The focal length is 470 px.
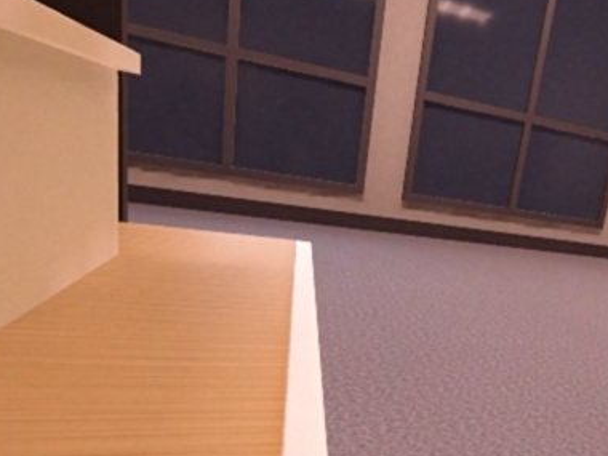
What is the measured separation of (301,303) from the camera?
10.79 inches

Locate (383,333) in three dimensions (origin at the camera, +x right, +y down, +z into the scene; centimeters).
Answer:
(22.8, 32.5, 135.3)

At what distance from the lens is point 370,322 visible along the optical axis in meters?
1.440

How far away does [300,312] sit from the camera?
0.258 meters

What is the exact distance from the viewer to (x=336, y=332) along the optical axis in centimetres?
135.0

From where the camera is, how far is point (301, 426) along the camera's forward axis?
152mm

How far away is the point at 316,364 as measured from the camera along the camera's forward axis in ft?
0.649

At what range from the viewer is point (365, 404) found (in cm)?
95.7

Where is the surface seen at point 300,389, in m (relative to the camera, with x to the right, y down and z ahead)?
(0.000, 0.061, 0.176)

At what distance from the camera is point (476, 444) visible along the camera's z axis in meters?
0.805

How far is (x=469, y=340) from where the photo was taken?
1331 mm
